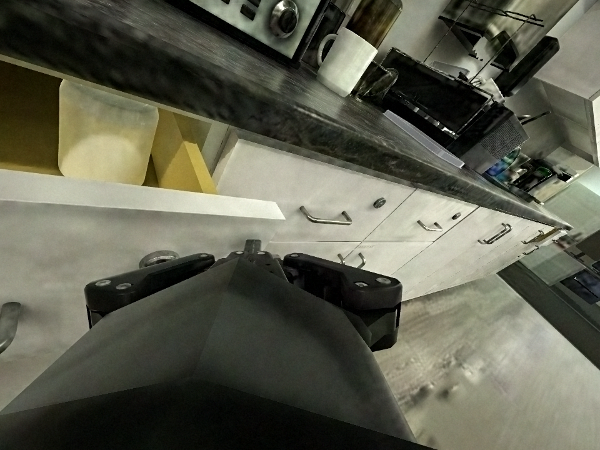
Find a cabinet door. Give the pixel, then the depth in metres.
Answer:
(524, 234), 1.673 metres

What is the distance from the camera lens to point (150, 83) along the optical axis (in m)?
0.168

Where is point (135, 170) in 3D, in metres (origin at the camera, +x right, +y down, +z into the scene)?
(-0.168, -0.055, 0.236)

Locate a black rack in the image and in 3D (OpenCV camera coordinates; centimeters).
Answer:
(417, 87), at (35.3, -43.3, 87.3)

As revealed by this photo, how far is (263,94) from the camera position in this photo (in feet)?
0.722

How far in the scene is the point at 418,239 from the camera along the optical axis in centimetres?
79.6

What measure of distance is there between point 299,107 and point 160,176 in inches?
6.76

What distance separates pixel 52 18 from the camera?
0.122m

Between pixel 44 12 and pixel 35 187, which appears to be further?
pixel 44 12

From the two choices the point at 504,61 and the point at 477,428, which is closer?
the point at 504,61

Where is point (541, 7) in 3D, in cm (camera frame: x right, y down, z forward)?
(74.0, -68.6, 93.2)

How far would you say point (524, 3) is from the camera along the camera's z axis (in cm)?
88.9

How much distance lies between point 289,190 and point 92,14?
248 mm

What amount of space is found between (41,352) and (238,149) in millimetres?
232

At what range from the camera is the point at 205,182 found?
0.201 m

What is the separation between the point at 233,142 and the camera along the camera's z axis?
0.255 metres

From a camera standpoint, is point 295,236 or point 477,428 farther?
point 477,428

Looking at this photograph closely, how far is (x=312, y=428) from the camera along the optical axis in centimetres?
2.4

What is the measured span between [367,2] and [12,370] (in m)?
1.013
